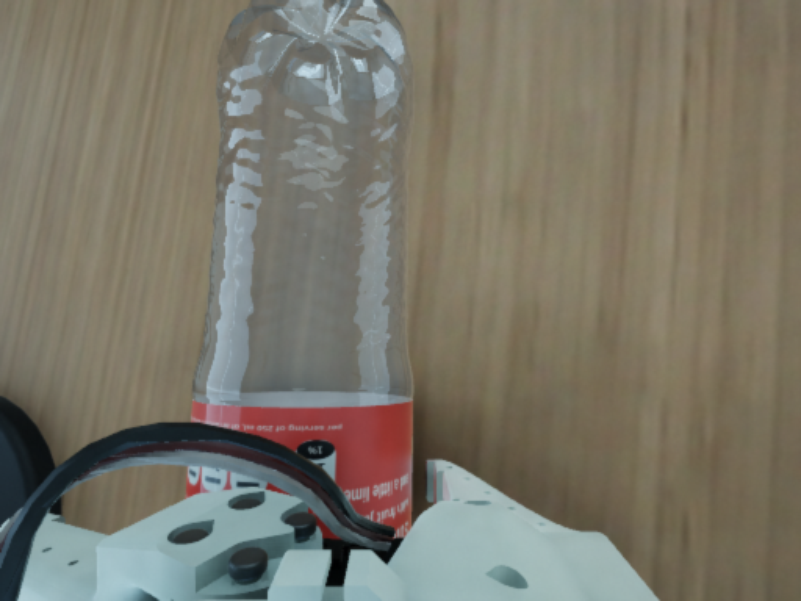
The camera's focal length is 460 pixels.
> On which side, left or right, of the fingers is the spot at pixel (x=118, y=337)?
Left, judging by the image.
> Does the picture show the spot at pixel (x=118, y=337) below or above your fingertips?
In the picture, the spot at pixel (x=118, y=337) is above the fingertips.
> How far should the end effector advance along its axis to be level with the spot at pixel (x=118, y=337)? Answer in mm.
Something like 60 mm.
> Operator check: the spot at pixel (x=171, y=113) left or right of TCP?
I'm going with left.
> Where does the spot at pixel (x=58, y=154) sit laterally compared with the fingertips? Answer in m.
0.160 m left to line up with the spot at pixel (x=58, y=154).
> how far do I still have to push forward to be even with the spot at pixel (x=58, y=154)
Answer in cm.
8.7 cm more.
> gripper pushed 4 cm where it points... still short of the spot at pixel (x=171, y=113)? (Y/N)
Y.
